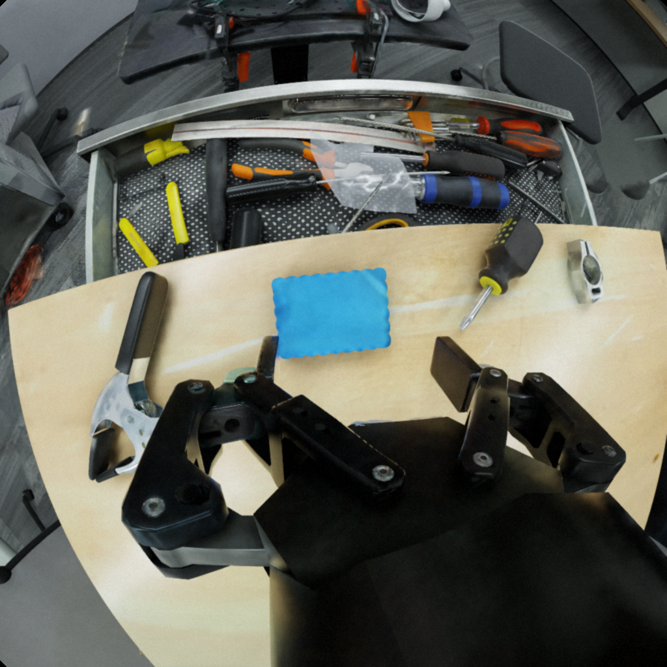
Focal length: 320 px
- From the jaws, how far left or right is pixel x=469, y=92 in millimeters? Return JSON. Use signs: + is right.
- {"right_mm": 171}
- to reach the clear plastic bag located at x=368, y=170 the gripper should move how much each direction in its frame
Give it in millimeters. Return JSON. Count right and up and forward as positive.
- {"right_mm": 46, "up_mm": 108, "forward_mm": 186}
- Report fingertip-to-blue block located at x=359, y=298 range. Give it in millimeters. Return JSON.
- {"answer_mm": 29}
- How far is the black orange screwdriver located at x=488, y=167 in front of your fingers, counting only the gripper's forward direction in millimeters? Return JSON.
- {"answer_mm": 190}
